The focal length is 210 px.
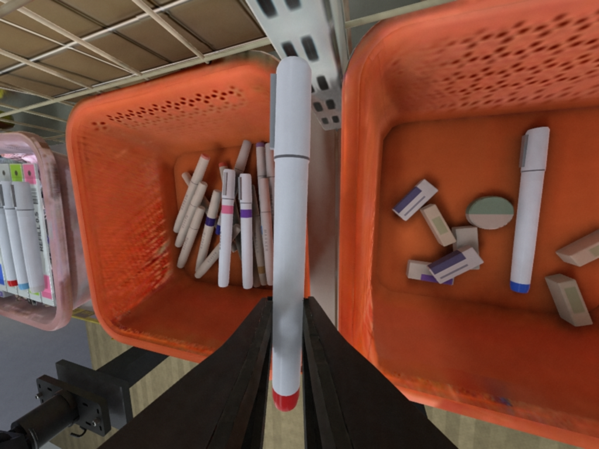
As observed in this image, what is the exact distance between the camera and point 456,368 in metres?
0.15

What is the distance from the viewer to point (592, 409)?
126mm

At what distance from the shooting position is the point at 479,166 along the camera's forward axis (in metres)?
0.19

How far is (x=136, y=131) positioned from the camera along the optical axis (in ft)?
0.78

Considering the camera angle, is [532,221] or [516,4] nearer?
[516,4]

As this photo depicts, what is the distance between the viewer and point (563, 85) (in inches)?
5.72

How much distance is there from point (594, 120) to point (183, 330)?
412mm

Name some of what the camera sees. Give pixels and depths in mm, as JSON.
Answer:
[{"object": "white marker", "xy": [286, 204], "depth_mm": 77}, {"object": "eraser", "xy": [565, 294], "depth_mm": 172}]

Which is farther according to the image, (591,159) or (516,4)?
(591,159)

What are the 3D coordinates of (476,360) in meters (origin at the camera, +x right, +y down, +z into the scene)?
(0.134, 0.103, 0.157)

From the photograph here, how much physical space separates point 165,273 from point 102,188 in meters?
0.13

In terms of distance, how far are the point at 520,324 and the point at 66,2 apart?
17.77 inches

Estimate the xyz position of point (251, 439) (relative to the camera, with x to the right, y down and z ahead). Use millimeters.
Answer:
(-14, 64, 62)

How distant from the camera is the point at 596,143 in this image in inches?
6.53

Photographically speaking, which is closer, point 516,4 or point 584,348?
point 516,4

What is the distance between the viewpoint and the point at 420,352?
0.543ft

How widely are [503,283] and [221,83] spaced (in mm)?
306

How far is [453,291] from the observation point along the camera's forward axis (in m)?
0.21
